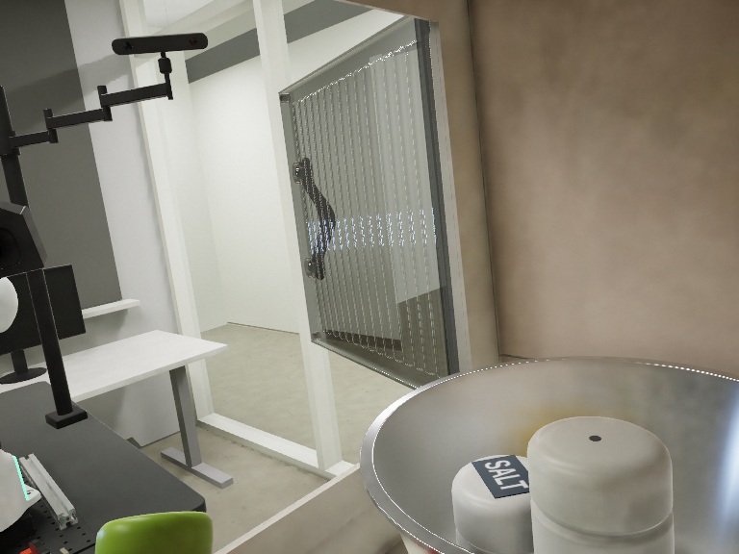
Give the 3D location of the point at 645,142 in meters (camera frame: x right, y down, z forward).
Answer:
(0.124, -0.061, 0.253)

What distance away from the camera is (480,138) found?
1.008 feet

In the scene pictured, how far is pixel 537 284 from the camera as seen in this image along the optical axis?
0.994ft

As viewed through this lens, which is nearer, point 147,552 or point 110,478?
point 147,552

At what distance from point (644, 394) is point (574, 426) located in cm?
9.2

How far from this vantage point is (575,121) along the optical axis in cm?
27.2

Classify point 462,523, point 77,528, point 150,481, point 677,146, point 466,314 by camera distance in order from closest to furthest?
1. point 462,523
2. point 677,146
3. point 466,314
4. point 77,528
5. point 150,481

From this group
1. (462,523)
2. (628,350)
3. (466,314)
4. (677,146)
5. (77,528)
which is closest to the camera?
(462,523)

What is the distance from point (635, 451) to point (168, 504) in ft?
3.033

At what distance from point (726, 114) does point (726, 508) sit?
155 mm

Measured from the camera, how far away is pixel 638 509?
13.8cm

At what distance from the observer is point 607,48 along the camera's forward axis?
0.256 metres

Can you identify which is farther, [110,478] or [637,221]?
[110,478]

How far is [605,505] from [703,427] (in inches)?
4.21

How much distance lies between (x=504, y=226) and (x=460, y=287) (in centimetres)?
4.3

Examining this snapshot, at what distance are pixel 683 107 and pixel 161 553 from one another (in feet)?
0.832

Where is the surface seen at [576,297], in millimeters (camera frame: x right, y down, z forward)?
(107, 11, 289)

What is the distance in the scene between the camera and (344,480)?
23.6 cm

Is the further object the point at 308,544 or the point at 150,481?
the point at 150,481

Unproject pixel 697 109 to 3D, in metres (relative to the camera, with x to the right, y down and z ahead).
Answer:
(0.138, -0.071, 0.237)

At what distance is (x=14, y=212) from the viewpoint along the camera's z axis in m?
0.327

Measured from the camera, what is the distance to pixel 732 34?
0.223m

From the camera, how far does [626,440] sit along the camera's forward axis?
0.498ft
